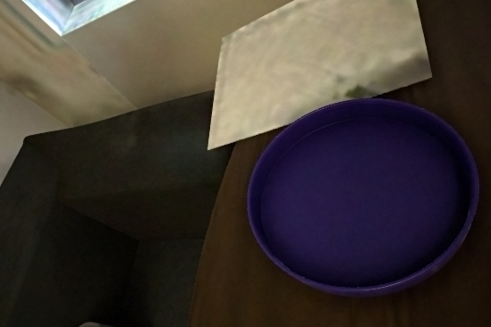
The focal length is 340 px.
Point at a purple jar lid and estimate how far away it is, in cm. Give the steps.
Position in the image: (353, 213)
Endpoints: (266, 147), (461, 244)
Size in the image = √((461 − 266)² + (244 − 147)²) = 218 px
Actual size ≈ 9.4 cm
Distance = focal length × actual size ÷ size in the image = 340 × 9.4 ÷ 218 = 14.7 cm
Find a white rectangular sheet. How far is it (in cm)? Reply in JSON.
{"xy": [303, 69], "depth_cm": 21.1}
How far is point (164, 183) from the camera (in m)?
0.771
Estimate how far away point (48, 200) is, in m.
0.929
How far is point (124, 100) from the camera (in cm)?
127.4
